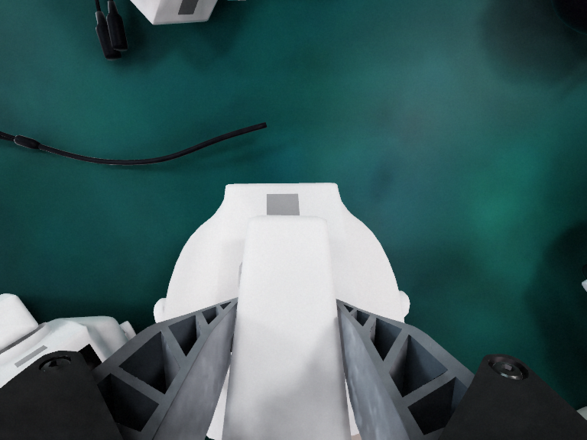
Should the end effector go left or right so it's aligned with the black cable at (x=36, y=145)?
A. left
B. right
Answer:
A
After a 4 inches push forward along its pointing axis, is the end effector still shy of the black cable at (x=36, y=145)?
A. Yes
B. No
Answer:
A
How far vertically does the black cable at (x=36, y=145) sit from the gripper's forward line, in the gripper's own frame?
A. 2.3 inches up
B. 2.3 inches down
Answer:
A
